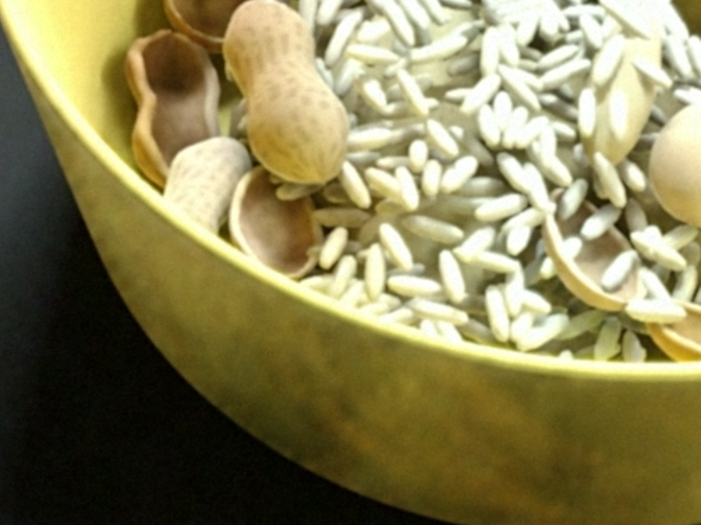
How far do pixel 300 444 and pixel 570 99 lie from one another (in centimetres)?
5.0

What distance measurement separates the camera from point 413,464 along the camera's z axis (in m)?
0.30

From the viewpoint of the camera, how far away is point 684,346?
12.44 inches

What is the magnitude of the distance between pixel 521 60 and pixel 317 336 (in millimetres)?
64

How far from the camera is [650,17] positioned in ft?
1.10

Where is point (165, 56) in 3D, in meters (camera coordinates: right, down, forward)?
(-0.020, -0.022, 0.349)

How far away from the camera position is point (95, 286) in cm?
33.8

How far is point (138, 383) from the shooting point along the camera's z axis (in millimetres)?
331

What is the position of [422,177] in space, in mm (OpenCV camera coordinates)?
(7, -9, 326)

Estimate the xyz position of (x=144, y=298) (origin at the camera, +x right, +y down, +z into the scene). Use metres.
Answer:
(-0.020, 0.003, 0.311)

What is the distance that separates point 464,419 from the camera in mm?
289

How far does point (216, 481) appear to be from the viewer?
32.4 centimetres

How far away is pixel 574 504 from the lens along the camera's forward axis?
305 mm

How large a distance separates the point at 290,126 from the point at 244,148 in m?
0.01

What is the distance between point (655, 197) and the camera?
333mm

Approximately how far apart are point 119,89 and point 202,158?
0.066ft

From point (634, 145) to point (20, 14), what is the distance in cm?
6.8

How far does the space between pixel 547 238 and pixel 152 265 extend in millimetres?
46
